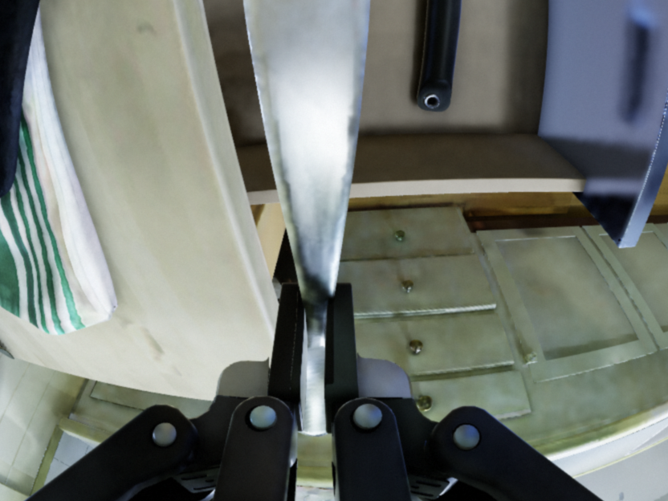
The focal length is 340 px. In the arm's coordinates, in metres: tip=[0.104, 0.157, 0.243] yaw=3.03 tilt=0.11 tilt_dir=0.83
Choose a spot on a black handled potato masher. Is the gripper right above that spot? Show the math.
Black handled potato masher: pixel (445, 38)
Going straight down, the gripper lands at: (338, 101)
Offset right in the image ~ 0.081 m
Offset up in the image ~ 0.065 m
Image right, in the arm's axes = (cos(yaw), sin(yaw)) = (cos(3.03), sin(3.03)) = (-0.994, 0.111)
Image up, in the arm's axes = (-sin(yaw), cos(yaw)) = (-0.111, -0.994)
Move = offset right * image right + offset up * image up = 0.081 * (-0.994, 0.111) + 0.065 * (-0.111, -0.994) = (-0.088, -0.056) m
New position = tip + move = (0.104, 0.157) + (-0.088, -0.056) = (0.016, 0.101) m
Distance to move = sqrt((-0.088)**2 + (-0.056)**2) = 0.104 m
Lined up (within 0.02 m)? 0.104 >= 0.02, so no
